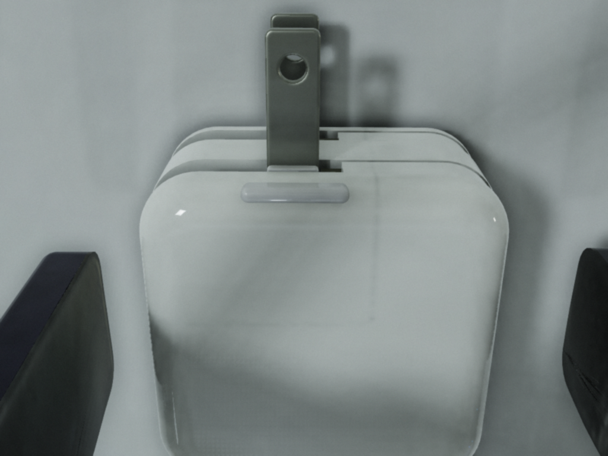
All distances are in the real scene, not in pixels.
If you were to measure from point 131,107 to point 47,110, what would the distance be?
1.3cm

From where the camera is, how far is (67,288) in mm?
82

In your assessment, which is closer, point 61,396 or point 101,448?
point 61,396

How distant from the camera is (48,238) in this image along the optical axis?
0.112m

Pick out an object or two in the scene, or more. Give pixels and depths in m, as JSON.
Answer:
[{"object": "white power adapter", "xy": [379, 329], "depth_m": 0.086}]

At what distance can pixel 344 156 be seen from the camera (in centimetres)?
8.8

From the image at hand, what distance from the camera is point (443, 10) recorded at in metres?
0.097

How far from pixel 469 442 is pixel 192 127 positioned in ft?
0.195

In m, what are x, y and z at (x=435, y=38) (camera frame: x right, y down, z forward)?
(0.019, -0.027, 0.099)

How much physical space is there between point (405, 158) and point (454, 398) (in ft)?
0.103

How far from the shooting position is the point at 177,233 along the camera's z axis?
3.17 inches

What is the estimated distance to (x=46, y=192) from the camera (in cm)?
10.9

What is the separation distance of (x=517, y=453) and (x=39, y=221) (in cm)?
9.4

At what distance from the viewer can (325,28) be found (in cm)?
9.8

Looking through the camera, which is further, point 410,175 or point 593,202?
point 593,202

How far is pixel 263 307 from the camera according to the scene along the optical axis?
8.5cm

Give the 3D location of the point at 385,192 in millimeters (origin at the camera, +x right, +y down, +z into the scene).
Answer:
(9, -4, 80)
